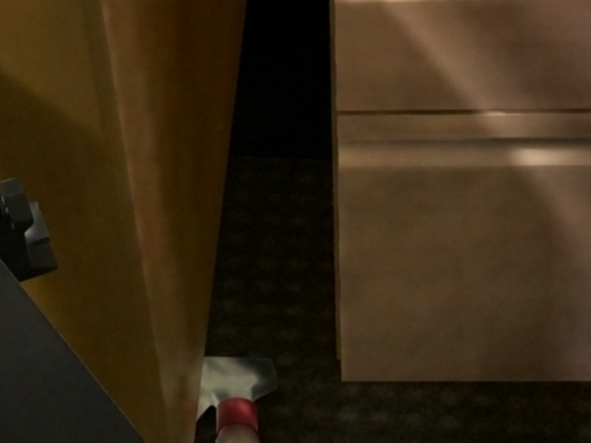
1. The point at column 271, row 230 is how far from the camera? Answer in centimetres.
about 153.2 centimeters
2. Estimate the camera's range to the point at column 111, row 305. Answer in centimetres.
about 98.7 centimeters
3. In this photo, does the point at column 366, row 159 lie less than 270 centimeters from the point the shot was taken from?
yes
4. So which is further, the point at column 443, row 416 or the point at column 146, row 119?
the point at column 443, row 416
